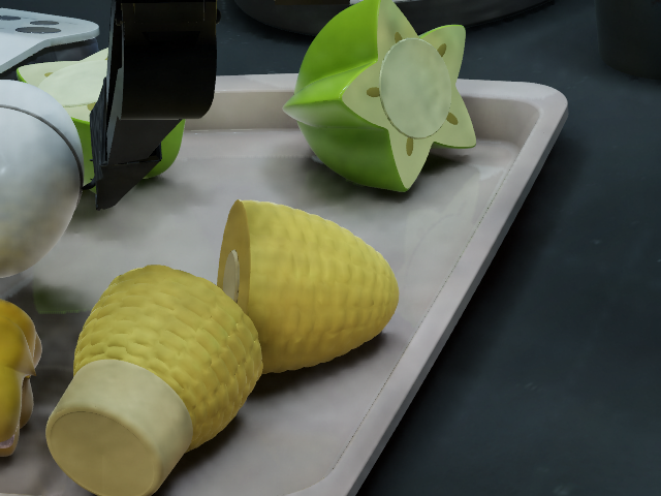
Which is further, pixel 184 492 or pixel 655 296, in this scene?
pixel 655 296

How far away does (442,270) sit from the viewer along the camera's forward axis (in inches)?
21.52

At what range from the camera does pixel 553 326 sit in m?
0.52

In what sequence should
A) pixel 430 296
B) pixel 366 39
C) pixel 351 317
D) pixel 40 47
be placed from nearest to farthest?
pixel 351 317, pixel 430 296, pixel 366 39, pixel 40 47

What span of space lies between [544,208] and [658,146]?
0.04m

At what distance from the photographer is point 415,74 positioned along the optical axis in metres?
0.58

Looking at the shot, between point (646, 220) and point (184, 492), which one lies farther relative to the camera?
point (646, 220)

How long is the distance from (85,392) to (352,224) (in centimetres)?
13.2

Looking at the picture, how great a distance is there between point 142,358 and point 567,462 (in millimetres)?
89

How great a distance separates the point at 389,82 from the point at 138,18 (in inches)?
5.02

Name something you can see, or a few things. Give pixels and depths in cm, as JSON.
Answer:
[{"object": "green half star fruit", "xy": [379, 110], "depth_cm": 57.6}]

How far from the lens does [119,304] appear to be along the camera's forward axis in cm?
47.5

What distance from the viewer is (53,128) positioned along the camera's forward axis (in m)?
0.53

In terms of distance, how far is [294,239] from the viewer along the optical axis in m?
0.50

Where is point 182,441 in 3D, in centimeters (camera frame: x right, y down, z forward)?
(-3.0, 3.9, 46.7)

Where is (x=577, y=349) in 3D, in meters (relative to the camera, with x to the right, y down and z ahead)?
(0.055, 0.022, 0.510)

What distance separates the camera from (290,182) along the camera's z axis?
0.60 m

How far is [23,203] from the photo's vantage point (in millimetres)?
515
